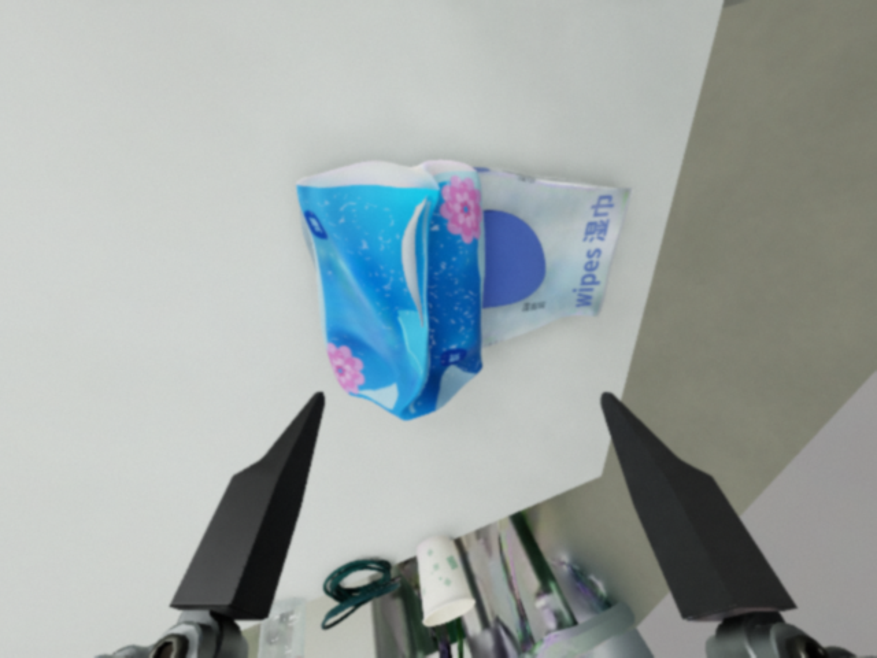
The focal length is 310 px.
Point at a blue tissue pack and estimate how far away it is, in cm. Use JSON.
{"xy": [391, 221], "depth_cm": 15.4}
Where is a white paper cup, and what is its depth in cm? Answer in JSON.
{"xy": [436, 558], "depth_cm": 44.0}
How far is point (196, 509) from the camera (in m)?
0.292
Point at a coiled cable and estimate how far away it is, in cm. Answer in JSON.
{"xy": [339, 596], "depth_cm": 45.3}
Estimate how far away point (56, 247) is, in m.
0.161
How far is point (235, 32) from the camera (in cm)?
13.9
